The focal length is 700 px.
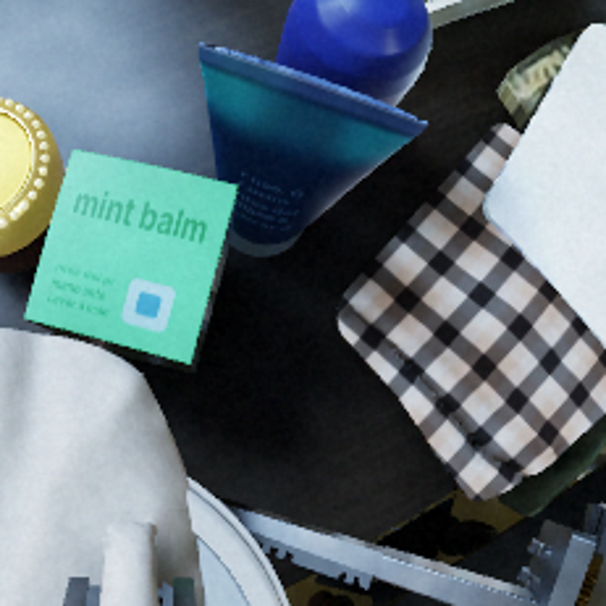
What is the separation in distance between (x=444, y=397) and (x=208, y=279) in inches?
4.78

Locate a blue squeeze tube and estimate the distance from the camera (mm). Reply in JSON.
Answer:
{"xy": [313, 124], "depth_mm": 168}

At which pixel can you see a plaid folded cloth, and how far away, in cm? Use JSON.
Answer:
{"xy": [449, 365], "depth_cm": 26.1}

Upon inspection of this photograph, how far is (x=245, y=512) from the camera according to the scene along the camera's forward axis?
0.165 meters

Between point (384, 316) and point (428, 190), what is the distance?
0.059m

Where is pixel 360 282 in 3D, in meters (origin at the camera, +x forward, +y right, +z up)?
(0.261, 0.022, 0.008)

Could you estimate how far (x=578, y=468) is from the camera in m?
0.282

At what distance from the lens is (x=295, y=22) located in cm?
18.5

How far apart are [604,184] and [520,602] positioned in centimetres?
18.0

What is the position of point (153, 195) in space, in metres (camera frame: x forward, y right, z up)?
(0.180, -0.038, 0.029)

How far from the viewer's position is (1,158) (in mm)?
196

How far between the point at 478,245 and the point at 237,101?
130 millimetres

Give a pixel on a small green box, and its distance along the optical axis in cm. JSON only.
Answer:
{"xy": [101, 247], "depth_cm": 17.6}

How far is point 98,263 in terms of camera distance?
17.5 cm

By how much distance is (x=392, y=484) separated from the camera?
26.4 centimetres

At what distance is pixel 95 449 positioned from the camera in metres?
0.119

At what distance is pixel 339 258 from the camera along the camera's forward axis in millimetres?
272
